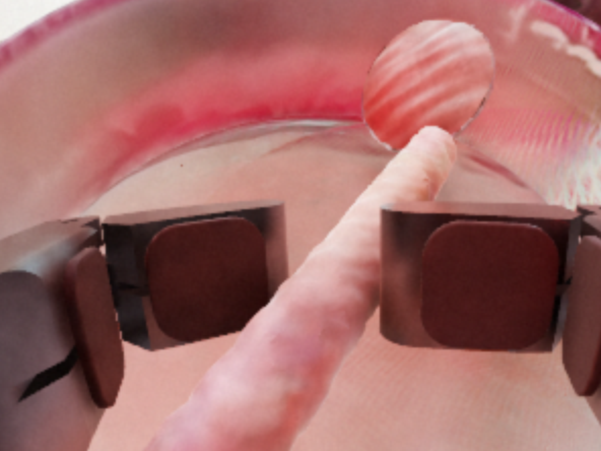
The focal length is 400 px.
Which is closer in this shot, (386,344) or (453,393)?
(453,393)

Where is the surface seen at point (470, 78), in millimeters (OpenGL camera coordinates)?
(91, 84, -200)

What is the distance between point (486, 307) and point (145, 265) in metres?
0.080

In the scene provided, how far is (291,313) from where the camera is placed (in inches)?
3.46

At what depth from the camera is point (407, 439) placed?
5.89 inches

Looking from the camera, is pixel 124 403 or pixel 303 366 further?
pixel 124 403

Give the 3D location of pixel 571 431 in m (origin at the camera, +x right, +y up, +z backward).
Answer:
(0.124, -0.093, -0.138)

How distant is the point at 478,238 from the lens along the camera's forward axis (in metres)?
0.080

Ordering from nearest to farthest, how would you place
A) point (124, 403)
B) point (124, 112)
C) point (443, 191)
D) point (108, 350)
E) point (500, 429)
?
1. point (108, 350)
2. point (500, 429)
3. point (124, 403)
4. point (443, 191)
5. point (124, 112)

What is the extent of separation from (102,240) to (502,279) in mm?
100

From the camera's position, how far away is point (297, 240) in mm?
238

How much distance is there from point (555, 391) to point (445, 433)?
2.40 inches

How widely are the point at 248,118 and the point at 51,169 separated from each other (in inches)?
6.88

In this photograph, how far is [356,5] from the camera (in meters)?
0.319

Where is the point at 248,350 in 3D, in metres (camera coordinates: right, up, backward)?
(-0.011, -0.025, -0.079)

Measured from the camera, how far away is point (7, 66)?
0.789 feet

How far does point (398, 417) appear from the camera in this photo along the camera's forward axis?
157 millimetres

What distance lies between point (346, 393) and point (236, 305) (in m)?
0.093

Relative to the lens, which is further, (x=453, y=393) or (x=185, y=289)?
(x=453, y=393)

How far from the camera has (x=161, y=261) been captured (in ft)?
0.302

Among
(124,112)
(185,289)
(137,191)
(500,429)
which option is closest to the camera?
(185,289)

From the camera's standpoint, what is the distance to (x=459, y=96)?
20.3 cm

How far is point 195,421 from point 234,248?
46 mm
